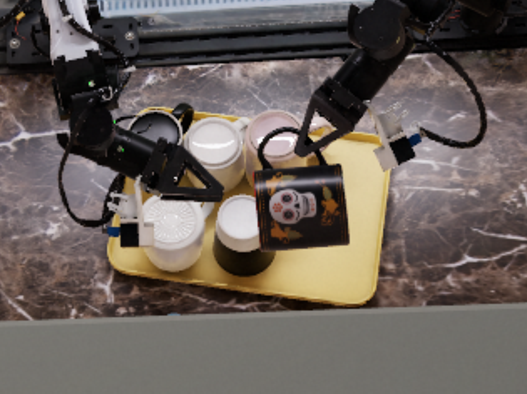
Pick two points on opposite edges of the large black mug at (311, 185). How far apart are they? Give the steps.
True size ≈ 11.2 cm
Opposite edges: (254, 191), (344, 183)
Size in the image = sqrt((344 - 254)^2 + (191 - 183)^2) = 90 px
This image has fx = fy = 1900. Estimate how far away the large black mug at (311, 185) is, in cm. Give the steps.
Distance from the camera = focal length * true size / size in the image = 1900 * 11.2 / 90 = 236.4 cm
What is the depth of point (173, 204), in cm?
264.8
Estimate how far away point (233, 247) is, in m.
2.612
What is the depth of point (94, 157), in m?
2.482
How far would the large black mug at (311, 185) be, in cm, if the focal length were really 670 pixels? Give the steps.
Distance from the camera = focal length * true size / size in the image = 670 * 11.2 / 90 = 83.4 cm
